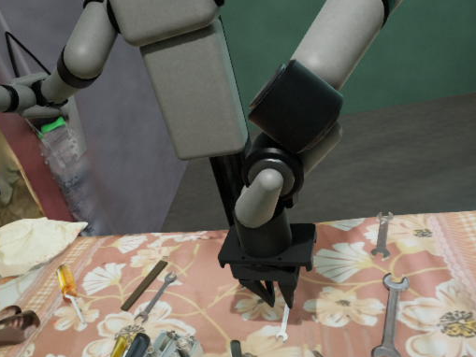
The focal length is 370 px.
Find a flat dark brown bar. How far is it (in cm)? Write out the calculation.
Location: (150, 278)
Edges: (123, 310), (164, 261)
Apparent span = √((164 − 123)² + (310 − 261)²) = 64 px
Actual span ≈ 10.9 cm
Depth = focal length × actual span ÷ apparent span = 370 × 10.9 ÷ 64 = 63.0 cm
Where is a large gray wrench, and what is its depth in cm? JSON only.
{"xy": [388, 331], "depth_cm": 41.1}
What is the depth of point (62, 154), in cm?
142.6
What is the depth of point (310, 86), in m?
0.30
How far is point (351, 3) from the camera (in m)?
0.35
